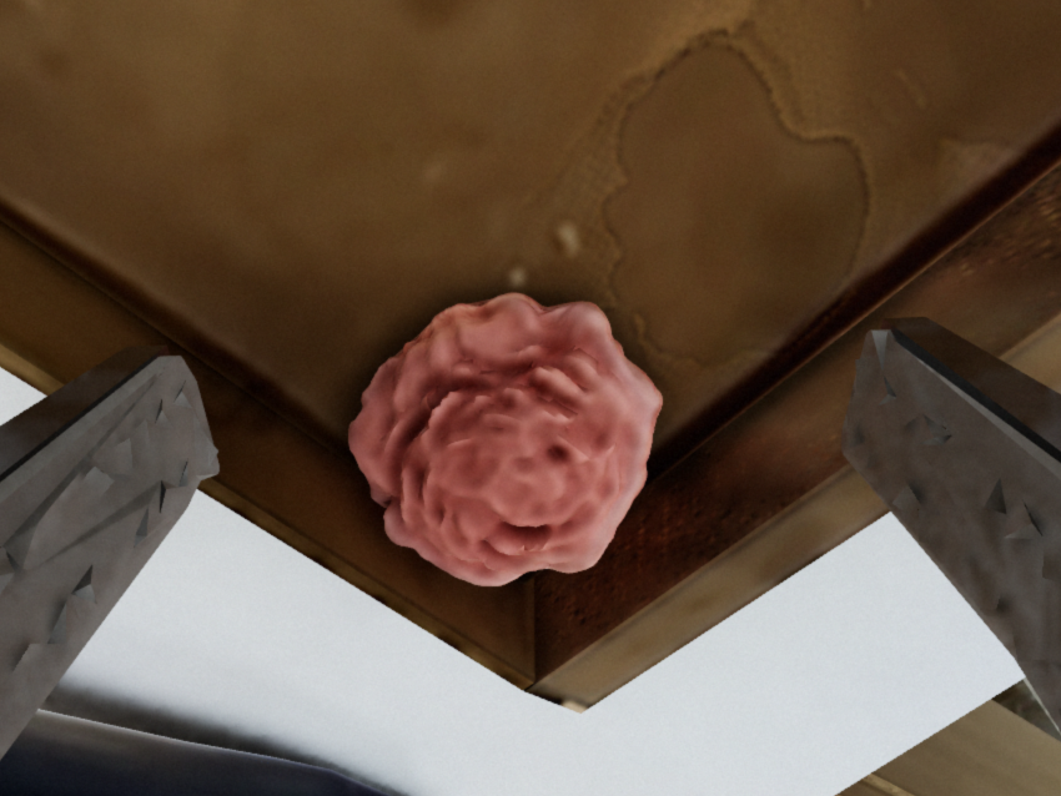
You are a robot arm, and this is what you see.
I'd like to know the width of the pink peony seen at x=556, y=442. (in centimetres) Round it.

5 centimetres, roughly.

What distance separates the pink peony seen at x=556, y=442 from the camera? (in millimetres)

It's 106 millimetres away.

